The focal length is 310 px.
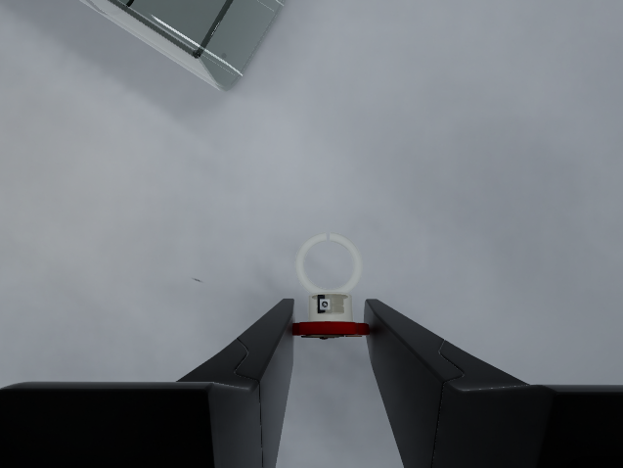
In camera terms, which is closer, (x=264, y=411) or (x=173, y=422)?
(x=173, y=422)

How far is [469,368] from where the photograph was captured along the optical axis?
63 mm

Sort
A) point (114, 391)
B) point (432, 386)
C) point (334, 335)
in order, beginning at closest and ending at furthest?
point (114, 391) → point (432, 386) → point (334, 335)

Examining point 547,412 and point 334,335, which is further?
point 334,335

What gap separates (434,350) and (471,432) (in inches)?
0.82

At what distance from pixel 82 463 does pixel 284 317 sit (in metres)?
0.055

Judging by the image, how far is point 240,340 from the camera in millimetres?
74

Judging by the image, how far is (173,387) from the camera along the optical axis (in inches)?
1.40

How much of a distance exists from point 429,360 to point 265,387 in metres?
0.034

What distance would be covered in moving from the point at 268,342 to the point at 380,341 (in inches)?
1.35

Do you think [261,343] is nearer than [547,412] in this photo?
No

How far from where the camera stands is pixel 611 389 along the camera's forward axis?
0.121ft

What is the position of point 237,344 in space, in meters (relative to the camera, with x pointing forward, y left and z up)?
(0.072, 0.018, -0.027)

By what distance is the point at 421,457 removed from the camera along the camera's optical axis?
2.67 inches

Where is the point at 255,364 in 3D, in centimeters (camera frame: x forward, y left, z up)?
(6.3, 1.2, -2.8)

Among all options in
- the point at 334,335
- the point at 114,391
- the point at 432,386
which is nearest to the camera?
the point at 114,391

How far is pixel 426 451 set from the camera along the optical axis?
2.57 inches

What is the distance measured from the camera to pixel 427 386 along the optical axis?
0.209ft

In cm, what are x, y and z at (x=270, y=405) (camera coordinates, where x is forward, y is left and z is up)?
(6.8, 0.9, -3.9)

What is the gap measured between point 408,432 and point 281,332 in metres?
0.037

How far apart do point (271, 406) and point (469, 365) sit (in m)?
0.043

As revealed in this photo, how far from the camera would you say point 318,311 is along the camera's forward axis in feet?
0.305

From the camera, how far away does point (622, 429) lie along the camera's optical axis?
3.7 centimetres
